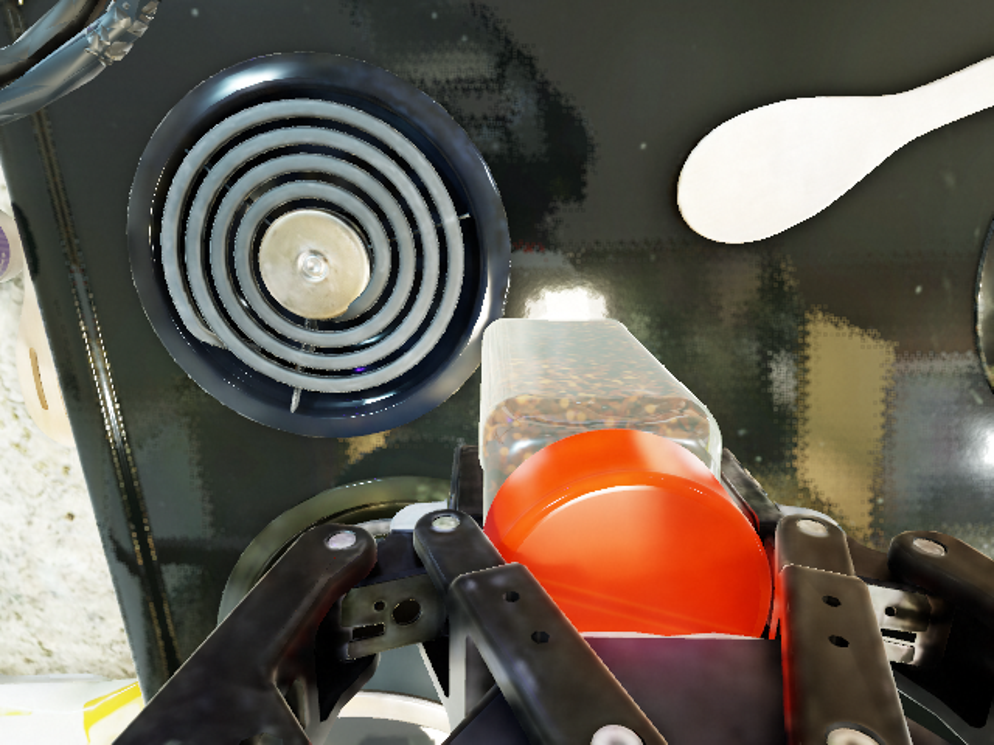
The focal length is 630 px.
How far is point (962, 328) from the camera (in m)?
0.322
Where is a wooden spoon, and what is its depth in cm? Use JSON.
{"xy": [769, 169], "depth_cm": 29.4}
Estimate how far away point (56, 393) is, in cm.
38.0
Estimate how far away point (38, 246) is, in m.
0.305
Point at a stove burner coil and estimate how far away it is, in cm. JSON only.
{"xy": [342, 284], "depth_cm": 30.5}
